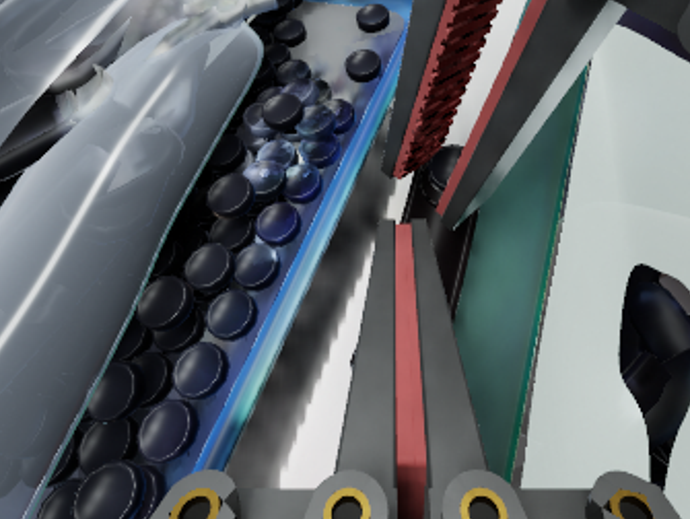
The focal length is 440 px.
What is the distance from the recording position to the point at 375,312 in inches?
3.87

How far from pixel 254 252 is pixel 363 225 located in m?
0.039

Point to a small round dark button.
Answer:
(167, 307)

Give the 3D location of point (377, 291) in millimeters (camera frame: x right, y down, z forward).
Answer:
(9, 6, 103)

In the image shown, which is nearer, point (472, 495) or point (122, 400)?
point (472, 495)

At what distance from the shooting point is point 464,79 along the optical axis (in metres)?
0.113

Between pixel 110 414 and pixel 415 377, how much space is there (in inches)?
3.88

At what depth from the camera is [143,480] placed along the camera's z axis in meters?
0.136

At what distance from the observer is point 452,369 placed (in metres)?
0.085

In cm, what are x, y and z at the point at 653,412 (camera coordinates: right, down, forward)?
(13.7, 6.5, 19.1)

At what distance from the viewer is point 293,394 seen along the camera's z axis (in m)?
0.145

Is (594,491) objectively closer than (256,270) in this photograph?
Yes

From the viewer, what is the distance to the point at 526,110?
8.5 centimetres

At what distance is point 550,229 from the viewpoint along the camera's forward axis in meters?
0.147

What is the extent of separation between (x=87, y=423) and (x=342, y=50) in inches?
6.73

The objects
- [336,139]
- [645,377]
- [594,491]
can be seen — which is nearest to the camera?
[594,491]

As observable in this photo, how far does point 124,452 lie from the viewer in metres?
0.142

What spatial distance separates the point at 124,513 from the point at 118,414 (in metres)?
0.024
